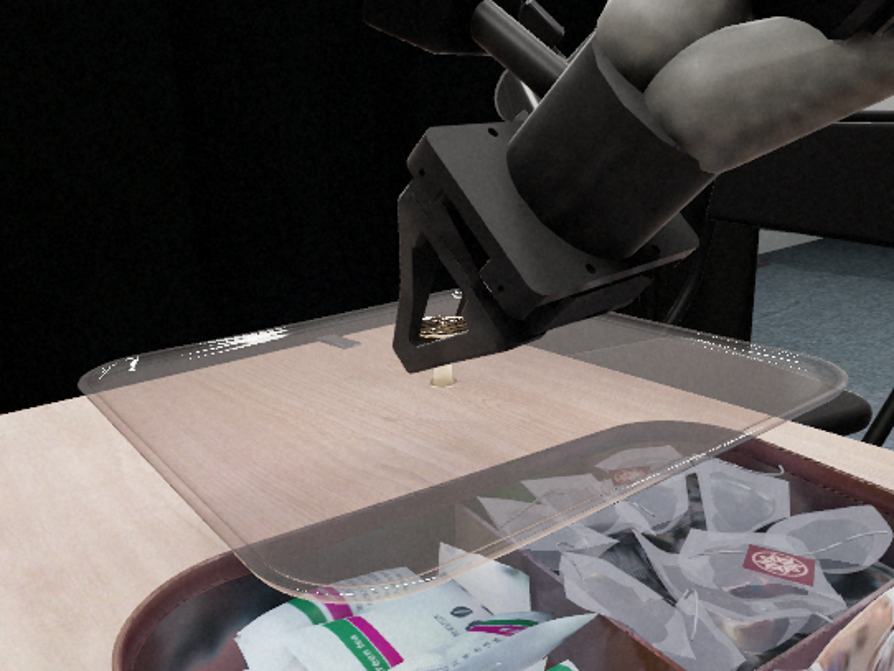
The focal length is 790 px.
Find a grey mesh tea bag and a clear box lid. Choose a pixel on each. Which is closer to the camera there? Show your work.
Grey mesh tea bag: pixel (657, 622), depth ≈ 23.4 cm
Clear box lid: pixel (289, 465), depth ≈ 26.2 cm
Comparison: 23.4 < 26.2
Closer to the camera: grey mesh tea bag
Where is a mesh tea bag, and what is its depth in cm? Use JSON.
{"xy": [833, 544], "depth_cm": 26.5}
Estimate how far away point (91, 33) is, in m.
1.241
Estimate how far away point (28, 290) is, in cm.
126.4
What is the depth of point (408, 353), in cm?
31.5
